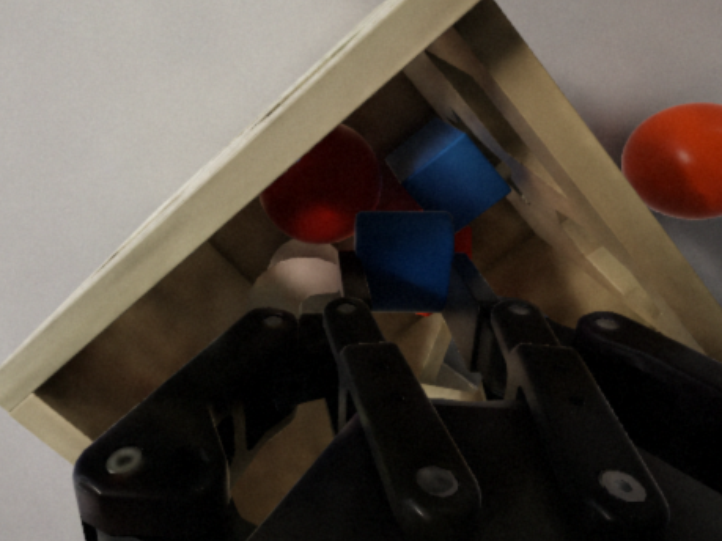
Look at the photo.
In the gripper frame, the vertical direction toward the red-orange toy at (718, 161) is up.
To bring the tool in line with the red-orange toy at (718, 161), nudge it right.
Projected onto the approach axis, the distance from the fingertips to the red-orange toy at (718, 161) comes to 4.0 centimeters.
